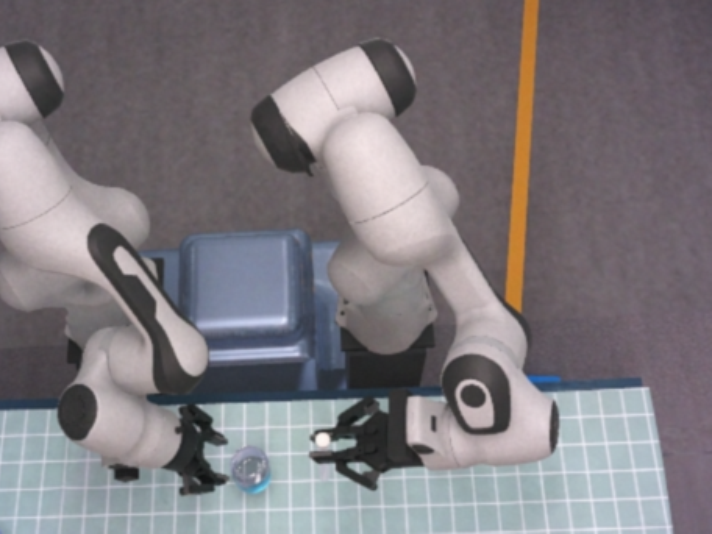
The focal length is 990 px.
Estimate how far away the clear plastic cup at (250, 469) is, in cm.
160.9
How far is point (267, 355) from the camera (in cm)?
185.5
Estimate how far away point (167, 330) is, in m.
1.286
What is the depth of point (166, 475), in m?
1.711
